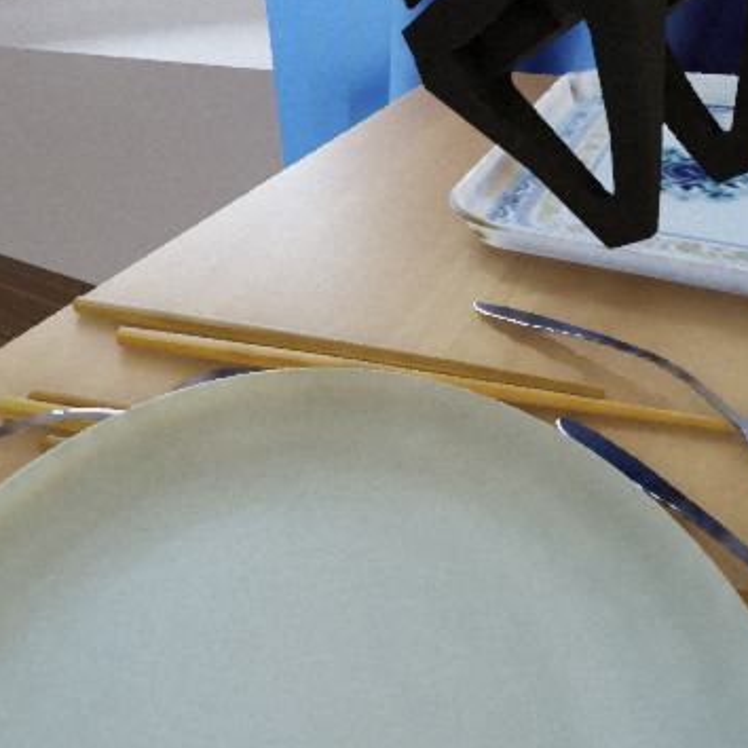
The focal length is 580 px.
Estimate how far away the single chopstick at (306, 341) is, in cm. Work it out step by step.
Actual size ≈ 23.6 cm
Endpoints: (72, 303), (606, 390)
Apparent size = √((606 - 72)² + (390 - 303)²) = 541 px
Depth = focal length × actual size / apparent size = 580 × 23.6 / 541 = 25.3 cm
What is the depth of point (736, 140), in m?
0.191
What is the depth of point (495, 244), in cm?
30.1
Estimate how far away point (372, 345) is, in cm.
24.2
